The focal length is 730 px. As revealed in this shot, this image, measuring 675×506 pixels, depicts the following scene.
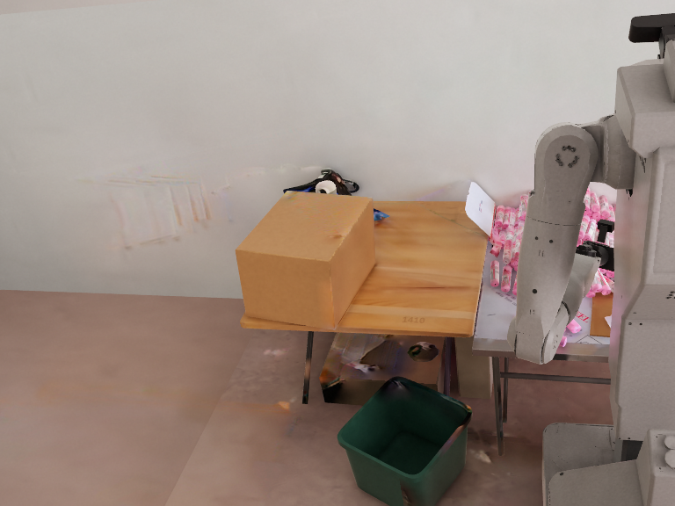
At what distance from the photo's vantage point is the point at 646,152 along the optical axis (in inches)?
48.11

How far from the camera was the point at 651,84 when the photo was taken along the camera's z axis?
1.243 meters

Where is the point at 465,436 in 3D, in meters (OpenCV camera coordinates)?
(0.406, 0.581, 2.314)

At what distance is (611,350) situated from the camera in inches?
71.07

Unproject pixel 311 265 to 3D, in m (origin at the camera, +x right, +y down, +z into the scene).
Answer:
(-0.076, 0.038, 2.147)

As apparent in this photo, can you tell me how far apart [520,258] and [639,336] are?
33.9cm

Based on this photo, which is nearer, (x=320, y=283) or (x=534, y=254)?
(x=534, y=254)

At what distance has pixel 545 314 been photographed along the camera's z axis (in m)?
1.555

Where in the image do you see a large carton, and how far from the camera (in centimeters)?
(314,289), 219.6 centimeters

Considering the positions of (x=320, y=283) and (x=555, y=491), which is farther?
(x=320, y=283)

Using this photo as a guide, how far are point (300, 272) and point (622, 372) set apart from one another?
94.0cm

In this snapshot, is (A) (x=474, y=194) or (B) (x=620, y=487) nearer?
(B) (x=620, y=487)

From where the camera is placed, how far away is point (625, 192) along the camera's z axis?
1.538 meters

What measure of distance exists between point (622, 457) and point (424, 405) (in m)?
0.714

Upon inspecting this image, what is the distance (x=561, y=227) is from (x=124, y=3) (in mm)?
1939

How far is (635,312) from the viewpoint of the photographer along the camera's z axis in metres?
1.546

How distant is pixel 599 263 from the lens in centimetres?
197.8

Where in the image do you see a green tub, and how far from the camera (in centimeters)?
(424,461), 243.7 centimeters

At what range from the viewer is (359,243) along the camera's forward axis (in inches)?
91.79
